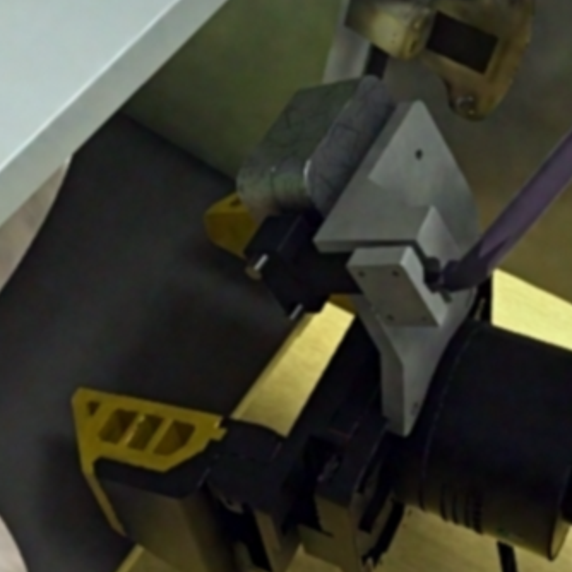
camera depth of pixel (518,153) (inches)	14
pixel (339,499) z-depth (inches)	11
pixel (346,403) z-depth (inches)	11
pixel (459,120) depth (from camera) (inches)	14
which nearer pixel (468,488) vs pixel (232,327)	pixel (468,488)
